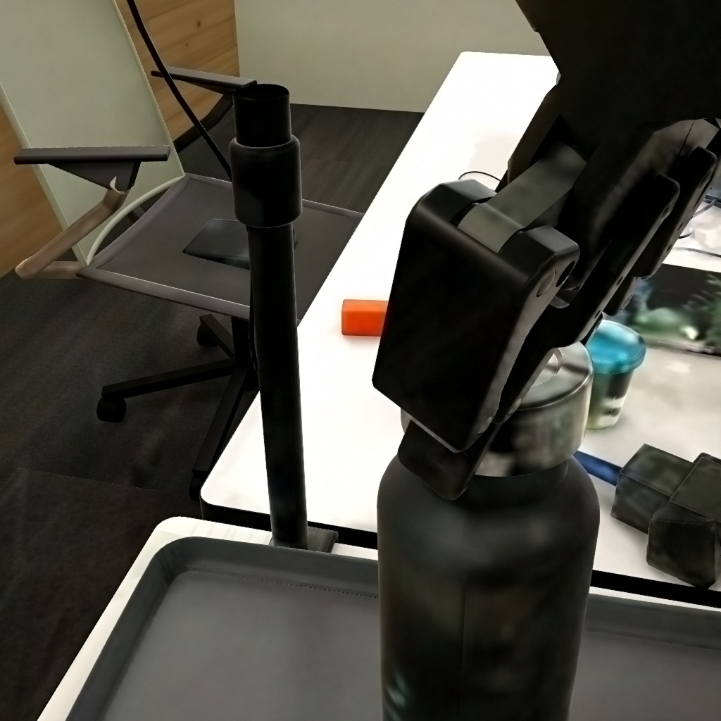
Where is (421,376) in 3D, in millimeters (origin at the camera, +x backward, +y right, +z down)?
(-176, 13, 3)

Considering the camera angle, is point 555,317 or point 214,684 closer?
point 555,317

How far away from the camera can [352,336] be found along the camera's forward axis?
846 millimetres

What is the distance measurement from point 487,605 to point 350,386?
1.742 ft

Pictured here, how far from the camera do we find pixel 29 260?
4.788 feet

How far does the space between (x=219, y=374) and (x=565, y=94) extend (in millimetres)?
1790

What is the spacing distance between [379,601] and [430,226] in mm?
176

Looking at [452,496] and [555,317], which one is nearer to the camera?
[555,317]

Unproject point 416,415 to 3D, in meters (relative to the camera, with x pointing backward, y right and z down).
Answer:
(-0.186, 0.013, 0.012)

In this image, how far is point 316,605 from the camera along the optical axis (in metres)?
0.543

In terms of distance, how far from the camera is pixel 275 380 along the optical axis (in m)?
0.483

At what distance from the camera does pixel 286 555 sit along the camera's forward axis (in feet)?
1.816

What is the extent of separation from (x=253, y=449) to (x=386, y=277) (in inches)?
13.12

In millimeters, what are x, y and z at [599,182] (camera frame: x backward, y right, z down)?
(-158, 46, -34)

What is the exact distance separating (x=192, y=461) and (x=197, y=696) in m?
1.375

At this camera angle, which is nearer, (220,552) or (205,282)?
(220,552)

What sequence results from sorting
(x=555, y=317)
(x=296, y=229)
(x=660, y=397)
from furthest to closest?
(x=296, y=229) > (x=660, y=397) > (x=555, y=317)

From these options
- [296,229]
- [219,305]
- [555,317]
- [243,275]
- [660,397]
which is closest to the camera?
[555,317]

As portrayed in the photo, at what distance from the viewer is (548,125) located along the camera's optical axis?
6.30 inches

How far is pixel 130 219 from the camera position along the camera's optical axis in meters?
1.927

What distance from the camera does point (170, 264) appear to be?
1.641 metres

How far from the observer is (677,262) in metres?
0.988

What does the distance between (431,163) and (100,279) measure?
2.202 feet
